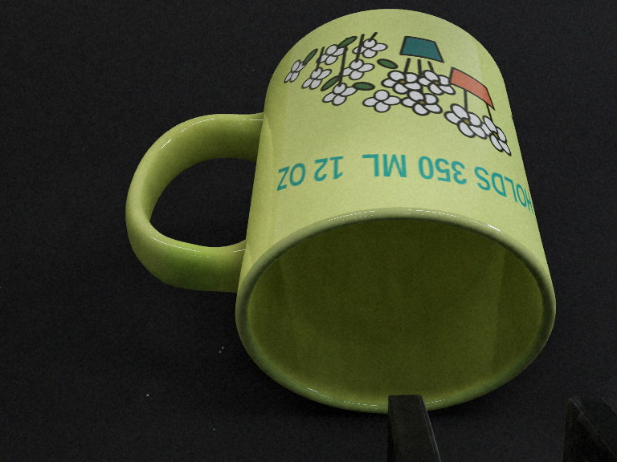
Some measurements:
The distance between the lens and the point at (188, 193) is 330 millimeters.
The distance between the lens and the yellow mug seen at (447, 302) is 275 millimeters.
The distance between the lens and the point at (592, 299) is 286 millimeters.
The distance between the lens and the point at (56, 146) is 352 millimeters.
